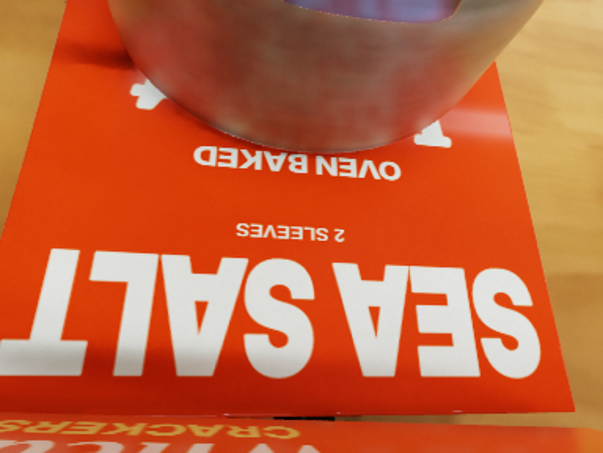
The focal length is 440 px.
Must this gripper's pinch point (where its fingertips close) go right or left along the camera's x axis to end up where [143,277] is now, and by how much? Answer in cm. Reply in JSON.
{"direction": "left", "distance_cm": 3.5}

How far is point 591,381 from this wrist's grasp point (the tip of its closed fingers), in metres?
0.122

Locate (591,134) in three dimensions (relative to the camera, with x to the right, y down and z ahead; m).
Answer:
(0.148, -0.047, 0.224)

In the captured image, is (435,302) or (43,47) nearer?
(435,302)

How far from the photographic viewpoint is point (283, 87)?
3.47 inches

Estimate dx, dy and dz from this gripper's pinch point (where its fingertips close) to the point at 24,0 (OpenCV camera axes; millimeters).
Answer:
(-122, -147, 67)

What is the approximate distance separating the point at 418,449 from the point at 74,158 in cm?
9.7

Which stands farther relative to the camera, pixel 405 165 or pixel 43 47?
pixel 43 47

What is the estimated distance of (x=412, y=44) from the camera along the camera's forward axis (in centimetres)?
7.8

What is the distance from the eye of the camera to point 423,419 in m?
0.155

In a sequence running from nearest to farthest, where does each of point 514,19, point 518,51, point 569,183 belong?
point 514,19, point 569,183, point 518,51

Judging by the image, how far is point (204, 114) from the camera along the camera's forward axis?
0.106m

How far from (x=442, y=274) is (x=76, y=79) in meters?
0.107

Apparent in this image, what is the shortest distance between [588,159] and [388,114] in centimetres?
17.0

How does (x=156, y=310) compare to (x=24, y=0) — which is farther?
(x=24, y=0)

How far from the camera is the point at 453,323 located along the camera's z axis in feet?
0.354

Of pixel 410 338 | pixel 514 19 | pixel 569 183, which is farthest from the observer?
pixel 569 183

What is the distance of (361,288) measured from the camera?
0.352ft

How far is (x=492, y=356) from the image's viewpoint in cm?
10.6

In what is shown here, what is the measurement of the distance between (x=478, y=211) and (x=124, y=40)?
4.03 inches

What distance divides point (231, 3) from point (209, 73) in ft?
0.067

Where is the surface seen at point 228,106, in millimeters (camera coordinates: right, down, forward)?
(-16, -27, 99)

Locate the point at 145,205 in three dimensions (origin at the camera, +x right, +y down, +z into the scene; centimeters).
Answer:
(-3.7, -0.5, 10.5)

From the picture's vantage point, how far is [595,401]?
169 millimetres

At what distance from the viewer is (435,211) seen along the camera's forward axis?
0.392 feet

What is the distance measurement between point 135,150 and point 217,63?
0.036 meters

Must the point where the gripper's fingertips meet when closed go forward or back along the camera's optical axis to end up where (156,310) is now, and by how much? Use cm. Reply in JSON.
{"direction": "back", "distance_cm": 3.1}
